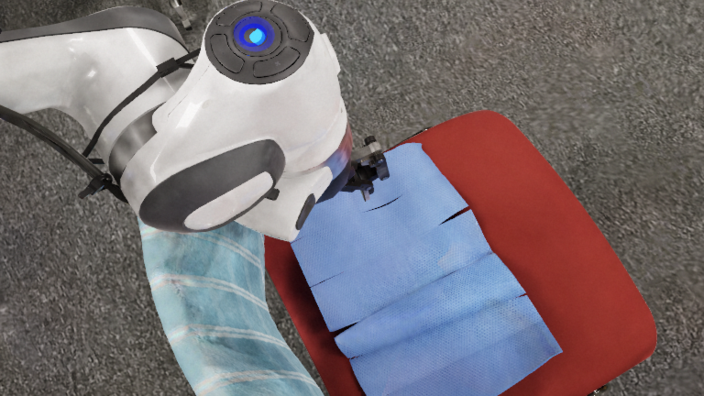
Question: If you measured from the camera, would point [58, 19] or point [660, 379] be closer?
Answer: point [660, 379]

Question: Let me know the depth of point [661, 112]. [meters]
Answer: 1.57 metres

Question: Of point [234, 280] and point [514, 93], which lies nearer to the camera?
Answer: point [234, 280]

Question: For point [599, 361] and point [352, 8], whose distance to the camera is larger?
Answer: point [352, 8]

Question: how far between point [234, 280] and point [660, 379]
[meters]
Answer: 0.91 metres

